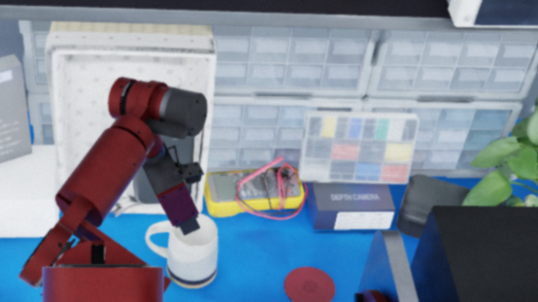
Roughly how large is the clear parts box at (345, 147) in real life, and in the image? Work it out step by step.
Physical span ~ 20.1 cm
Edge pixels: (301, 146), (414, 149)
Apparent span = sqrt((414 - 301)**2 + (149 - 146)**2) = 113 px
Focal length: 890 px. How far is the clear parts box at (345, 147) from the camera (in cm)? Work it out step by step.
Distance = focal length * physical span / apparent span = 890 * 20.1 / 113 = 158.3 cm
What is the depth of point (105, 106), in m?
1.493
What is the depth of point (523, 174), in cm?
141.8
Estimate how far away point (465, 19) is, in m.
1.208
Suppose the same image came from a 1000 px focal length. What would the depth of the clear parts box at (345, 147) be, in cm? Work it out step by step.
Distance = focal length * physical span / apparent span = 1000 * 20.1 / 113 = 177.9 cm
